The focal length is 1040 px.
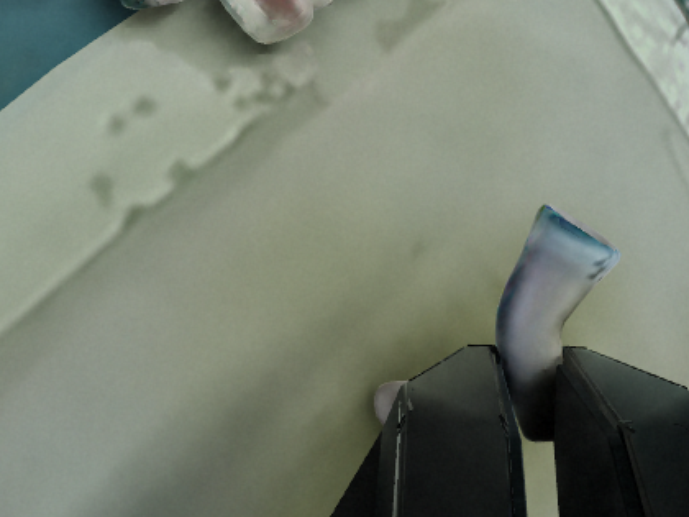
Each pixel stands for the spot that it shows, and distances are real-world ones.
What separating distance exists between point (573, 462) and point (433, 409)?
1.8 centimetres

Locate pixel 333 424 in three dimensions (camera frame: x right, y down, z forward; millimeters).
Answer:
(-2, 24, 152)

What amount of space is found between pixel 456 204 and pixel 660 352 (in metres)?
0.051

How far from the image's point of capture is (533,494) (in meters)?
0.170

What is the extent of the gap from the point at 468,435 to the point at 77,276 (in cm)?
7.7

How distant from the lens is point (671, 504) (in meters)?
0.064

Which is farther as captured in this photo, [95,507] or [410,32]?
[410,32]

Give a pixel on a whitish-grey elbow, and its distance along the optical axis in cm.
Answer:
[548,274], 9.7 cm

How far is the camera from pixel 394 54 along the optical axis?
0.159 m

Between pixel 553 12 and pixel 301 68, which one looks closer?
pixel 301 68

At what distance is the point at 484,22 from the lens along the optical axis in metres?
0.168

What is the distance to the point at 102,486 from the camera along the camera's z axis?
135 millimetres

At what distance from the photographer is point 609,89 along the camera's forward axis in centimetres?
18.1

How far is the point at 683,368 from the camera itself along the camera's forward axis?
18.8 centimetres

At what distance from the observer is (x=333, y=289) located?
15.2 cm

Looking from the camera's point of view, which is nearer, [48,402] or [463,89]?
[48,402]

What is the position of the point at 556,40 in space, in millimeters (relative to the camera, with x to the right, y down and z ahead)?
(36, -37, 175)
